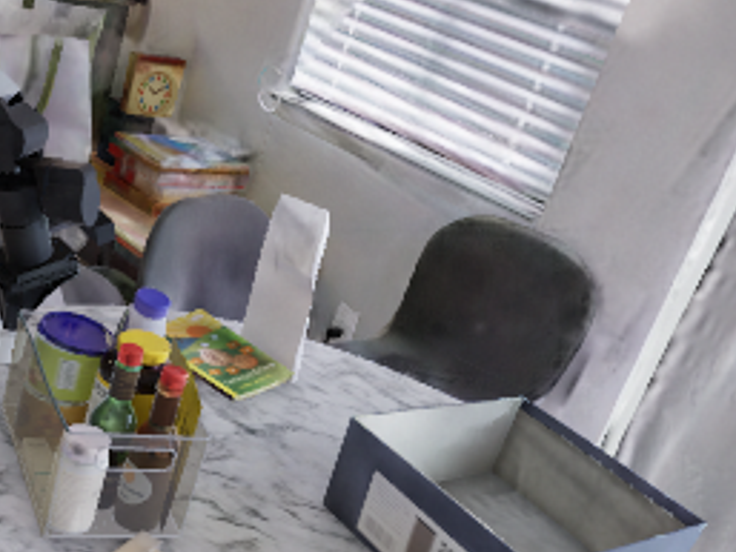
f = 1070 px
> What is the depth value of the spot at pixel (124, 195), in m? Tell me briefly.
About 2.91 meters from the camera.
> What is the distance between the spot at pixel (147, 536) and the clear plastic bin near (95, 487), measured point to point, in m? Tell me briefly.
About 0.08 meters.
> Which lies at a shorter distance from the camera: the clock near (141, 101) or the clear plastic bin near (95, 487)? Tell me briefly.
The clear plastic bin, by the look of it.
> Depth to the white package near (304, 250), please. Answer in m. Answer in a sentence.
I'd say 1.45 meters.
> What's the distance from my viewpoint to the spot at pixel (579, 473), in m? Tell me briefly.
1.35 meters from the camera.
